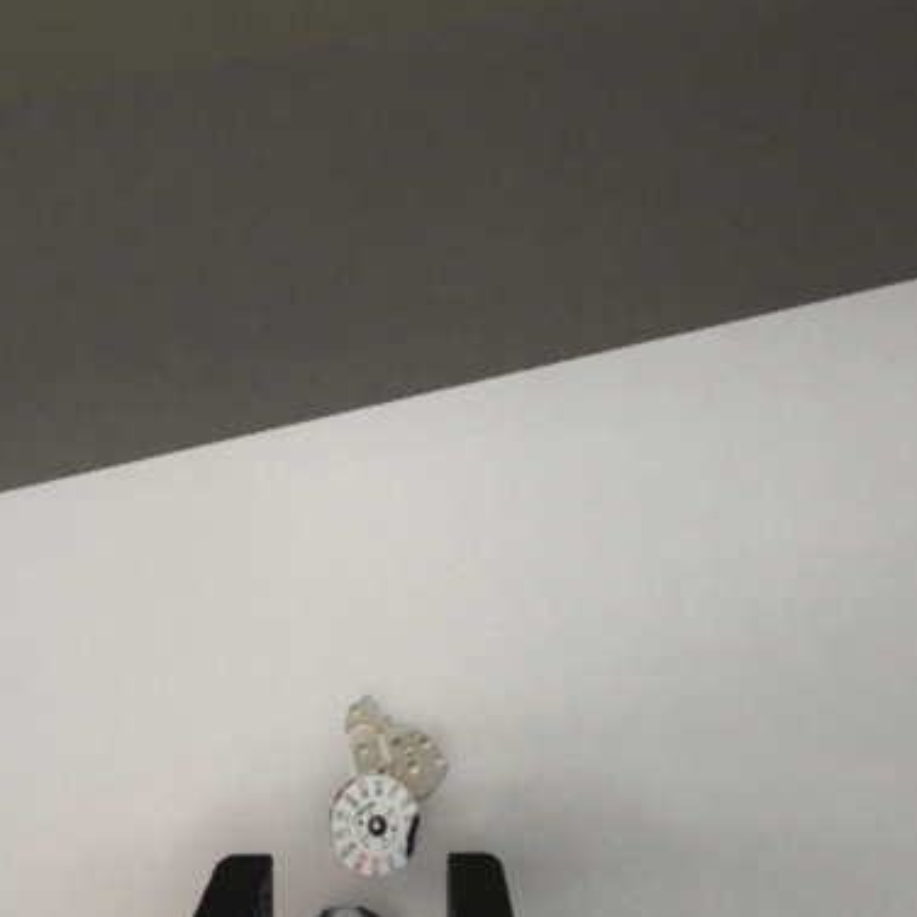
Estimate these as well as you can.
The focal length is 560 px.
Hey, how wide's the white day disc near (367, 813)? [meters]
0.017 m
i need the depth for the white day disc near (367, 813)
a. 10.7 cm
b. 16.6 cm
a
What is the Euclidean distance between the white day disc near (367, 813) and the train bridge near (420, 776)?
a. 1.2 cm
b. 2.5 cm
a
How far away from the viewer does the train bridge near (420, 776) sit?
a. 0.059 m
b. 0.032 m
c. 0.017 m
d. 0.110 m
d
